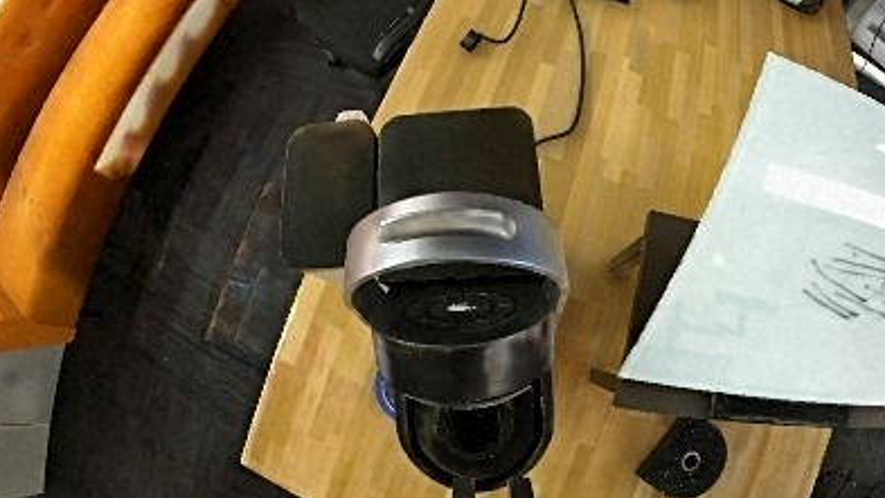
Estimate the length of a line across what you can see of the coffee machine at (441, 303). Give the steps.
Actual size ≈ 12.0 cm
Opposite edges: (351, 311), (567, 293)
Apparent size = √((567 − 351)² + (311 − 293)²) = 217 px
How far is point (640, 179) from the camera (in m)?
0.638
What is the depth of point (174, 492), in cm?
115.1
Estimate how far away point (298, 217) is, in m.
0.316
